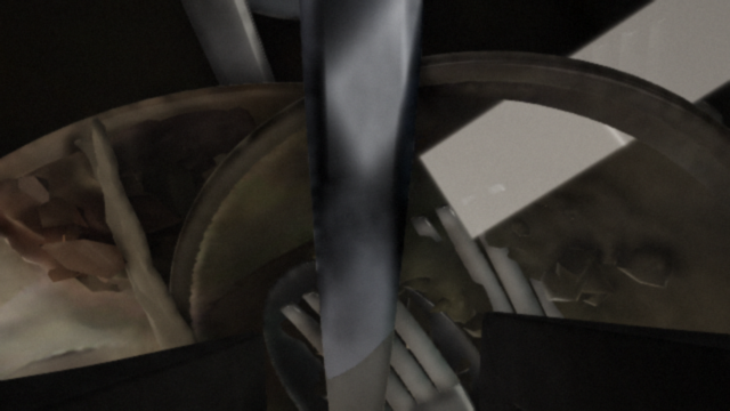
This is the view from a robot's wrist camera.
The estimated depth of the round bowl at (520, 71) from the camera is 6.4 centimeters.
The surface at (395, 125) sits 6.6 centimeters from the camera.
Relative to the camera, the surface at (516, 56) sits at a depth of 6.4 centimeters.
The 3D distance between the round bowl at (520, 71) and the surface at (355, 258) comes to 3.4 centimeters.
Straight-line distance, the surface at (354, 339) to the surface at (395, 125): 3.5 centimeters.
